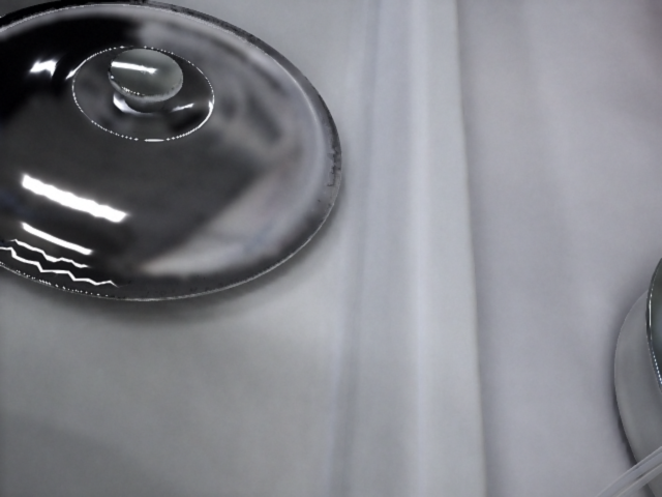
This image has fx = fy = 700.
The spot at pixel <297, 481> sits 12 centimetres from the camera.
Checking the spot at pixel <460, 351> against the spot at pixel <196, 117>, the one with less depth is the spot at pixel <460, 351>.
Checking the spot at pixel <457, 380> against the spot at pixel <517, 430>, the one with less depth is the spot at pixel <457, 380>.
